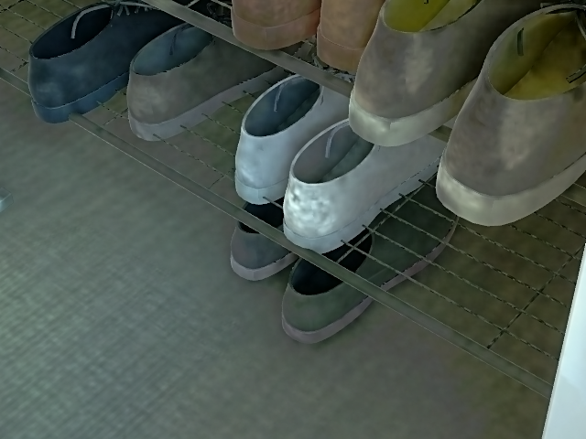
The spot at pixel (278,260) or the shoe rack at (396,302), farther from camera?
the spot at pixel (278,260)
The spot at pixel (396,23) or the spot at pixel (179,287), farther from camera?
the spot at pixel (179,287)
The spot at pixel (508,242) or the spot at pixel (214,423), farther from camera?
the spot at pixel (508,242)
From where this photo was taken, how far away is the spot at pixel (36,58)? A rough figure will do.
approximately 1.07m
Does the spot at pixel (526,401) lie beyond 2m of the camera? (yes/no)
no
